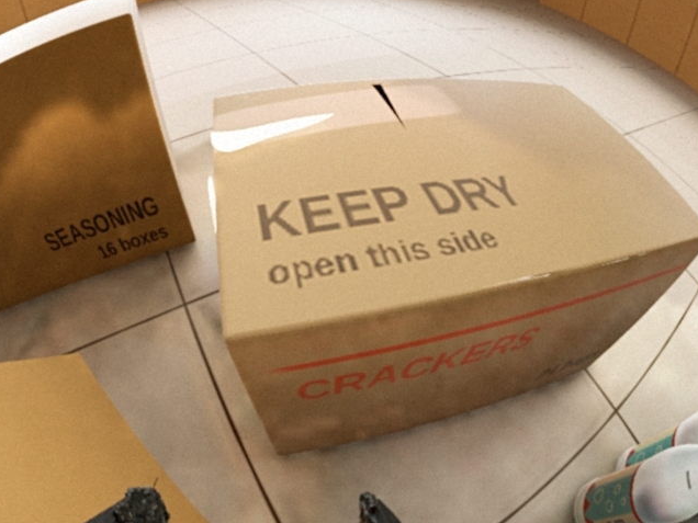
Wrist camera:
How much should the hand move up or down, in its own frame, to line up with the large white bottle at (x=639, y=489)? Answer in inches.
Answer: Down 6.0 inches
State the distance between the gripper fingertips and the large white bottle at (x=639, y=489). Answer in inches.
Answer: 13.5 inches
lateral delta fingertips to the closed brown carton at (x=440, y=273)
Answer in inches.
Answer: Right 3.1 inches
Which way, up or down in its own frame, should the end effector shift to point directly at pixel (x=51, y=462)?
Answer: Down
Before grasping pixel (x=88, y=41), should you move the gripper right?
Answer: No
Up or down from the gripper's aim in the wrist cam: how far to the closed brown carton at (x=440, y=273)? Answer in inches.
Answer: Up 1.1 inches
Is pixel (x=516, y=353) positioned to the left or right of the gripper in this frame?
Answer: Right
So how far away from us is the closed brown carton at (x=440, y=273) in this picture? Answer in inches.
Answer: 7.1 inches
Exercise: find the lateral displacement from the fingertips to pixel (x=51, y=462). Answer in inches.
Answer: Left 5.8 inches
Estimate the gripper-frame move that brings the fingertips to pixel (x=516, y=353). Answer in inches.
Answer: Right 6.7 inches / down 1.9 inches / forward 6.7 inches
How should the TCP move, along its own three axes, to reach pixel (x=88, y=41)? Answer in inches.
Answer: Left 7.8 inches / up 8.7 inches / forward 10.6 inches
